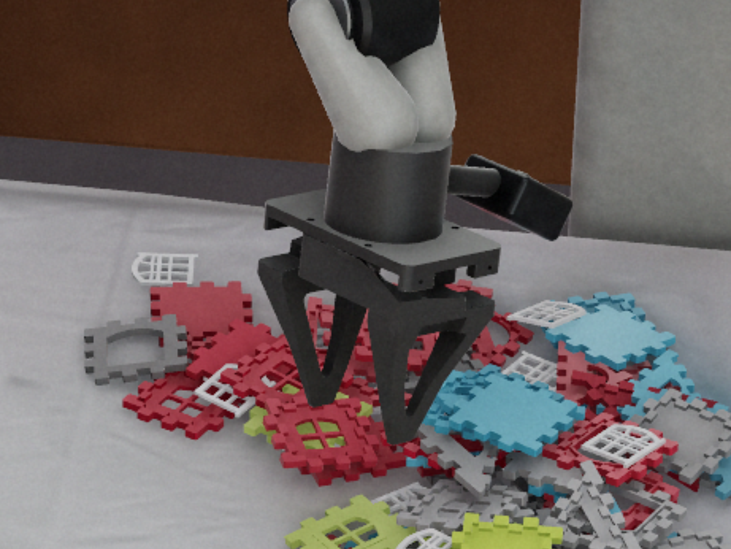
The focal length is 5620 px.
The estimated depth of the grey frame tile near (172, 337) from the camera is 2.9 meters.
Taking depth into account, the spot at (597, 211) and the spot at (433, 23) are 0.4 meters apart.
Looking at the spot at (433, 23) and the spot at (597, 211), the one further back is the spot at (597, 211).
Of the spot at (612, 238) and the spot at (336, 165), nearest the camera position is the spot at (336, 165).
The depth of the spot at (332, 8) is 2.6 meters.
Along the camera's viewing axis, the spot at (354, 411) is 2.8 meters out.
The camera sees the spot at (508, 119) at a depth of 4.5 meters.
